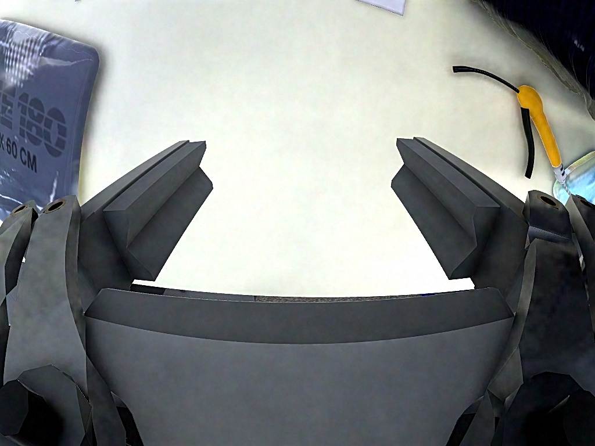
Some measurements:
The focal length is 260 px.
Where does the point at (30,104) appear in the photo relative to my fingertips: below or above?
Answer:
above
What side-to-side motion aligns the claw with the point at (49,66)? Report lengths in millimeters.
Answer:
left 342
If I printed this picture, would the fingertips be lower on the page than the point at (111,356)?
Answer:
no
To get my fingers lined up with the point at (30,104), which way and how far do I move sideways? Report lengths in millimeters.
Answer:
left 410
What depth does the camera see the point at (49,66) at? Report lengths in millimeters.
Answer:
189
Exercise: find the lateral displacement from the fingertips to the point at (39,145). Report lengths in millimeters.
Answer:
left 411
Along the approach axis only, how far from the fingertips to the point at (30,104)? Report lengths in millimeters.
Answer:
160
